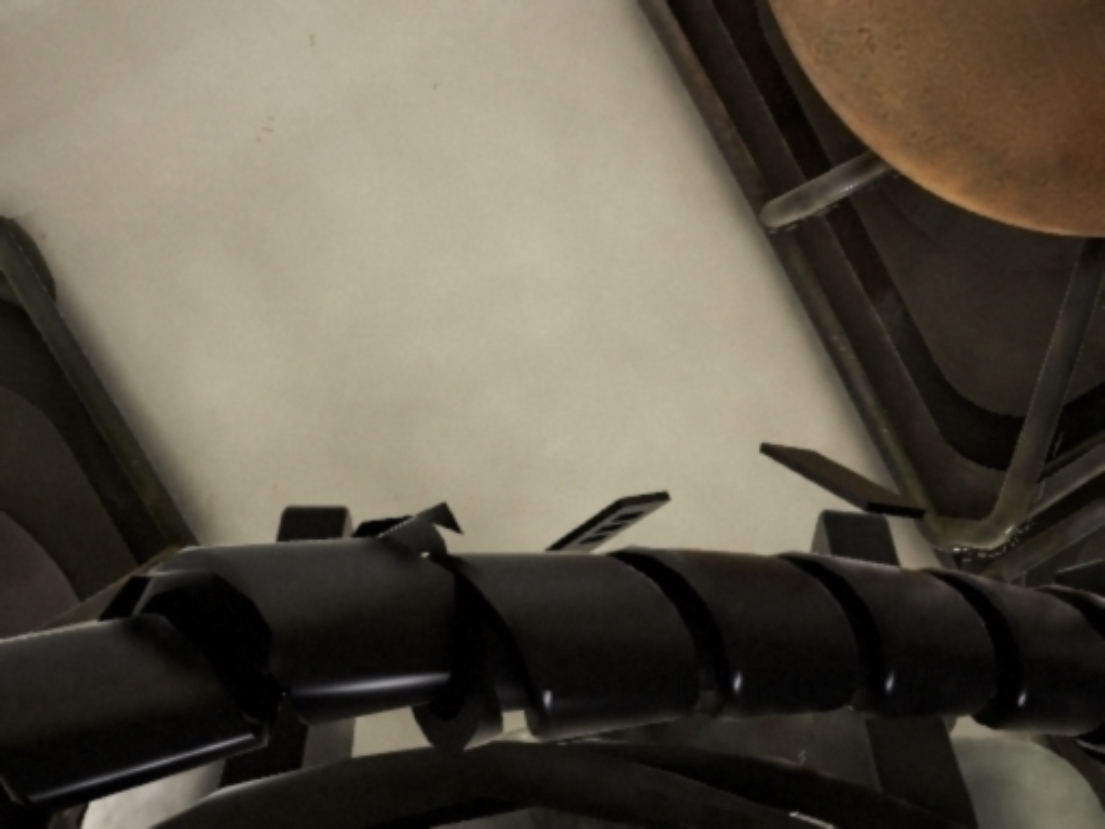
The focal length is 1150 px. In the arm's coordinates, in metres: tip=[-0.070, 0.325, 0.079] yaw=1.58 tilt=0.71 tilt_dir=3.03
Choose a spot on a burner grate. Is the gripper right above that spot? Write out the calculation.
Burner grate: pixel (737, 156)
Spot straight below the gripper: (498, 419)
Gap right in the image ≈ 0.064 m
Gap up in the image ≈ 0.069 m
Image right, in the arm's axes = (cos(yaw), sin(yaw)) = (cos(1.58), sin(1.58)) = (-0.009, 1.000)
Image up, in the arm's axes = (-sin(yaw), cos(yaw)) = (-1.000, -0.009)
Move = gap right × image right + gap up × image up = 0.064 × (-0.009, 1.000) + 0.069 × (-1.000, -0.009) = (-0.070, 0.063) m
New position = tip + move = (-0.070, 0.325) + (-0.070, 0.063) = (-0.140, 0.388) m
Length of the move = √((-0.070)² + 0.063²) = 0.094 m
Lined up (within 0.02 m)? 0.094 ≥ 0.02, so no
